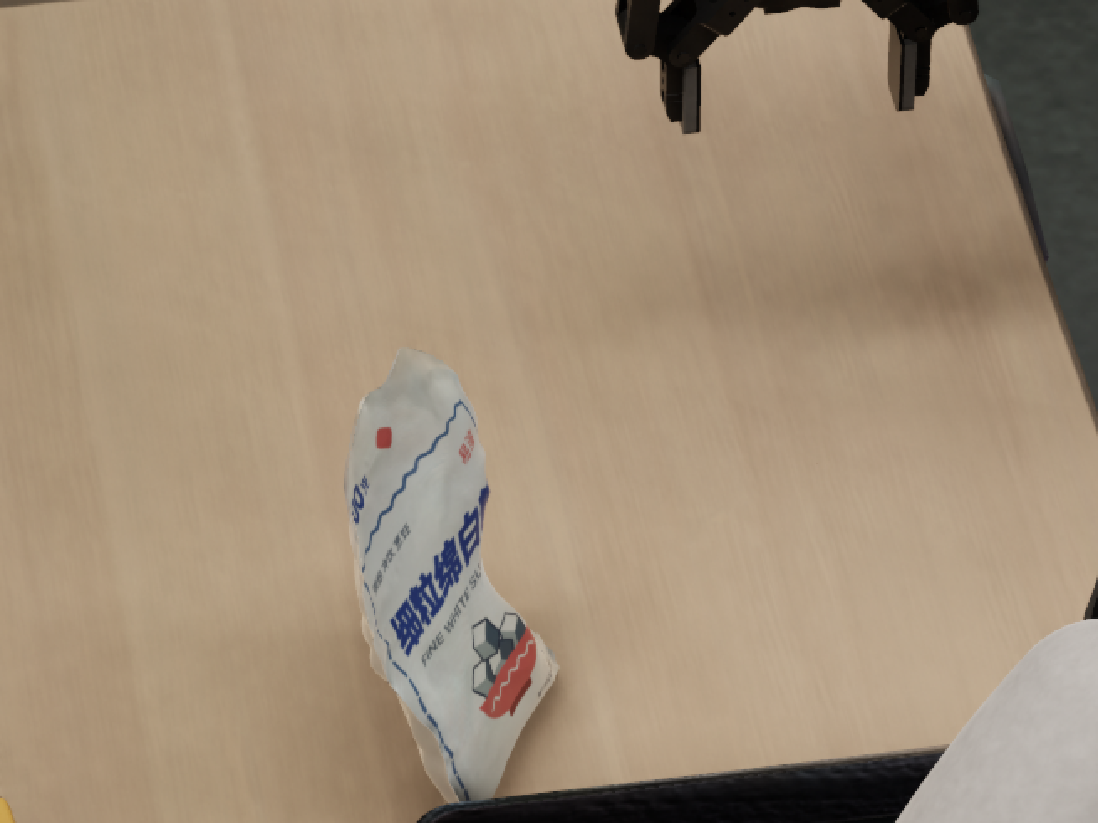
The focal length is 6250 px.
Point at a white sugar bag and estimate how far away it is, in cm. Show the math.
Location: (429, 441)
Opposite edges: (374, 389), (501, 775)
Size in the image = sqrt((501 - 374)^2 + (775 - 389)^2) = 406 px
True size: about 17.0 cm
Distance = focal length * true size / size in the image = 6250 * 17.0 / 406 = 261.7 cm
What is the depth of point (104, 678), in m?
2.58
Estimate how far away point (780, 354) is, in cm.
272.1
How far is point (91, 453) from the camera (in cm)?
266.7
